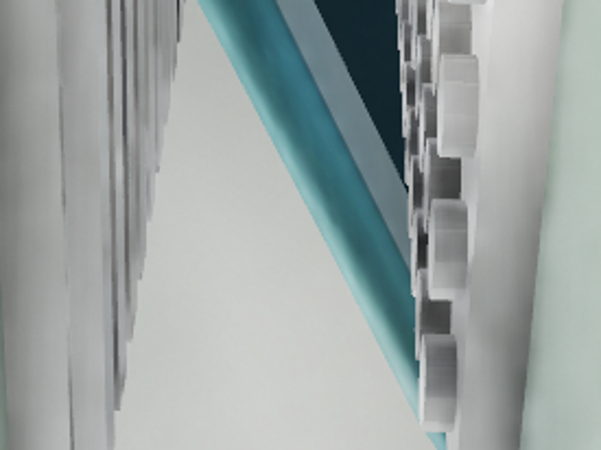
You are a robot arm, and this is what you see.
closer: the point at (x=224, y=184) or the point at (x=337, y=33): The point at (x=224, y=184).
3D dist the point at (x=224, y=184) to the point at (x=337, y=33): 81.0 cm.
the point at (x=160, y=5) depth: 8.2 cm.
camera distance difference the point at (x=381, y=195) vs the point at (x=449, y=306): 26.9 cm.
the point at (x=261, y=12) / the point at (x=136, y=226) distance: 23.8 cm.
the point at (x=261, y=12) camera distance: 31.2 cm.
